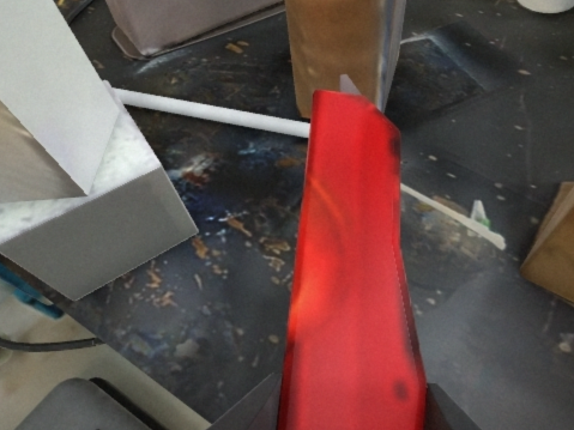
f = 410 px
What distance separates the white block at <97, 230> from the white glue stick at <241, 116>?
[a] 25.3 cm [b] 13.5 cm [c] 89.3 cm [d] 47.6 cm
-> b
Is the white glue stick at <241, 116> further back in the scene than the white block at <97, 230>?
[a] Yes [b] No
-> a
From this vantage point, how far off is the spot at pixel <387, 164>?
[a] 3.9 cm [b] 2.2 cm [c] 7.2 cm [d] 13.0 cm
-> d
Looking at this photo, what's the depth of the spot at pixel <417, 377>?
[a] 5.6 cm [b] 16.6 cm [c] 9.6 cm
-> c
